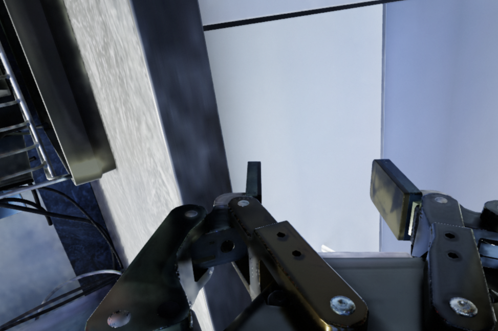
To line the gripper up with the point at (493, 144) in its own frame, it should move 29.0 centimeters to the right and 7.6 centimeters down.
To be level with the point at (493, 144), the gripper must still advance 27.6 centimeters.
